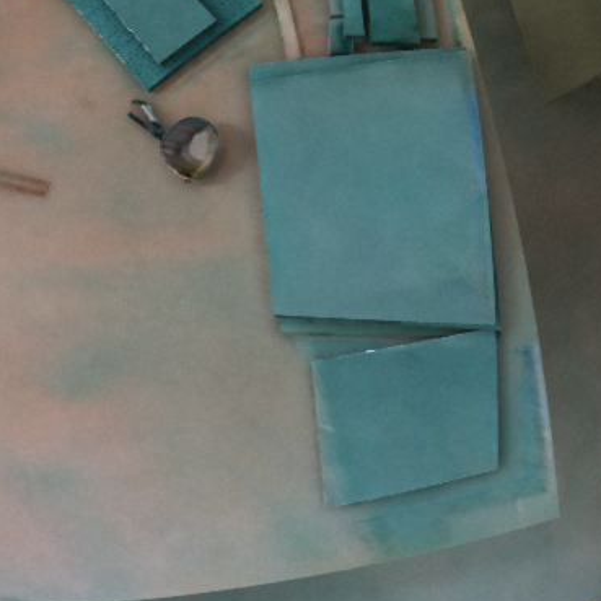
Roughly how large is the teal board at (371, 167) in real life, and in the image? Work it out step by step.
True size ~ 34.7 cm
Opposite edges: (361, 65), (386, 320)
Size in the image = sqrt((386 - 361)**2 + (320 - 65)**2) = 256 px
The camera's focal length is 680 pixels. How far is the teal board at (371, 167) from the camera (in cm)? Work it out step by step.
Distance = focal length * true size / size in the image = 680 * 34.7 / 256 = 92.2 cm
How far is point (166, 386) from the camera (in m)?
0.907
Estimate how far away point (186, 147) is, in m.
0.888
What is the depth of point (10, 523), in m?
0.903
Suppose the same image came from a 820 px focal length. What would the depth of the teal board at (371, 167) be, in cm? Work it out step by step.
Distance = focal length * true size / size in the image = 820 * 34.7 / 256 = 111.1 cm
